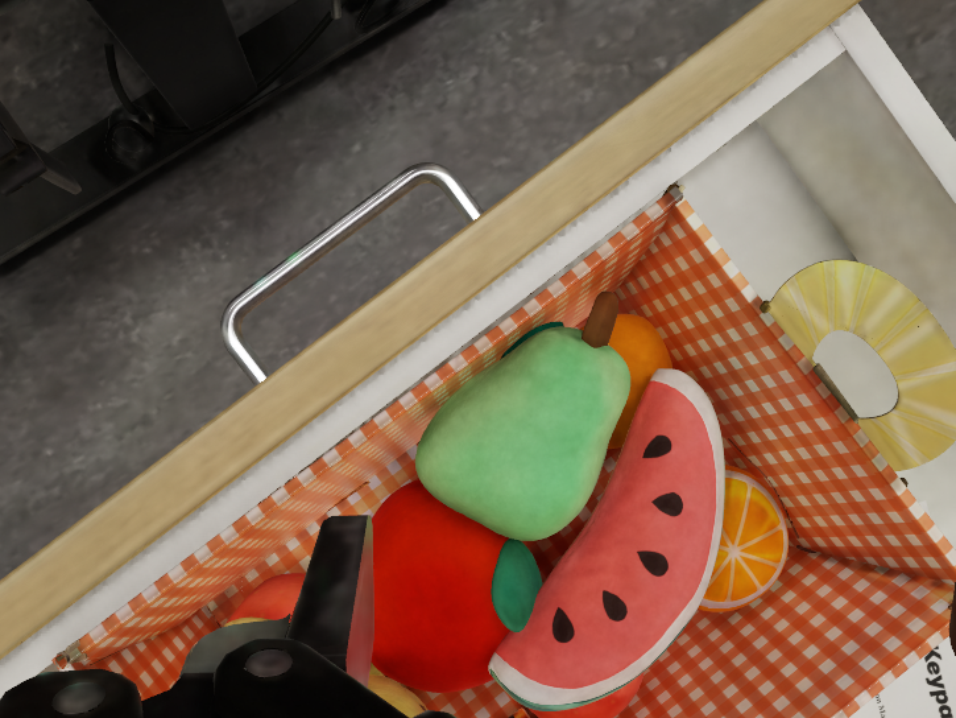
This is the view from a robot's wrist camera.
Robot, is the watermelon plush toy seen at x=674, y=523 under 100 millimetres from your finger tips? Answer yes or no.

No.

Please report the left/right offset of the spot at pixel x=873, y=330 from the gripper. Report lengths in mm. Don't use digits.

Right: one hundred ten millimetres.

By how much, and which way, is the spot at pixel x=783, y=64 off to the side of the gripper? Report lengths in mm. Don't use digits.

Right: eighty-three millimetres.

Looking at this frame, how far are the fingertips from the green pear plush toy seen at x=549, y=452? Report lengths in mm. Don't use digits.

One hundred ninety-one millimetres.

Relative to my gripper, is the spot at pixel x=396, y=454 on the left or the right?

Left.

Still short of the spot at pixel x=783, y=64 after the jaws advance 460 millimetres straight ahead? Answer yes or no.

No.

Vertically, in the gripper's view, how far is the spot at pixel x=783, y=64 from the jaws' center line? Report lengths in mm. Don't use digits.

Up: seventy-one millimetres.

